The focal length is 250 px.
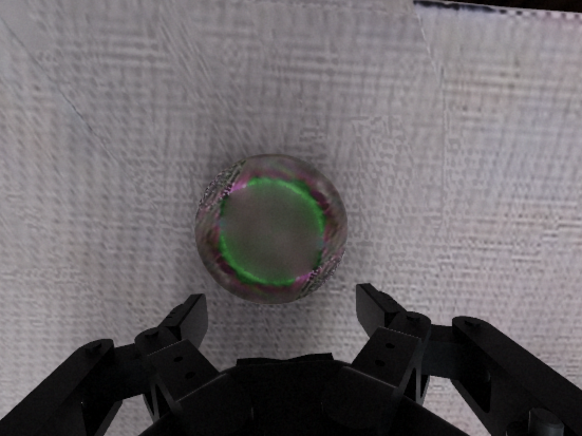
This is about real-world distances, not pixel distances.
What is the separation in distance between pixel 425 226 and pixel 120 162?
24.3 centimetres

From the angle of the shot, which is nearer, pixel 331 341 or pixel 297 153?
pixel 297 153

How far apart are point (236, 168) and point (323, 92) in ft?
0.344

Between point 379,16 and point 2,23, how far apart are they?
0.260 m

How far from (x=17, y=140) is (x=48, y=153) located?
0.023 meters

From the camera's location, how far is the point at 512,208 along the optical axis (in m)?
0.211

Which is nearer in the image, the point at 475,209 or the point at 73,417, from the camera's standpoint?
the point at 73,417

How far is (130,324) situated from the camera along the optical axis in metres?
0.196

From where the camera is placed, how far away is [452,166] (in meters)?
0.202

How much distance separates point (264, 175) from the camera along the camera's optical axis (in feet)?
0.416

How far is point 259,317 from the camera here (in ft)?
0.671

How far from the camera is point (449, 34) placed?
190 mm

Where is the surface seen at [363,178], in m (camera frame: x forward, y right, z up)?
(0.198, 0.056, 0.030)

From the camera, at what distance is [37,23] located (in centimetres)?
16.5

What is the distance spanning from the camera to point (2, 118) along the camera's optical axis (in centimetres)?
17.0

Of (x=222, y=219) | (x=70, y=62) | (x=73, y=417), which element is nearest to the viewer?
(x=73, y=417)

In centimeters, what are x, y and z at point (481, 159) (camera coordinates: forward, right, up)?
(20.4, 14.7, 4.5)

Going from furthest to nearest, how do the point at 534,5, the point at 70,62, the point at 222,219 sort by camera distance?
the point at 534,5 > the point at 70,62 > the point at 222,219

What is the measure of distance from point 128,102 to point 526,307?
1.191 feet

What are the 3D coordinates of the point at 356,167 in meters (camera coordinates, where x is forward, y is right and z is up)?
(0.196, 0.049, 0.039)

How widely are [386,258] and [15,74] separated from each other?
1.005ft

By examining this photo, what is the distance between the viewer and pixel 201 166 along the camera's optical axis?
18.6 cm

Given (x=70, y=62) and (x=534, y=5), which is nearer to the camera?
(x=70, y=62)
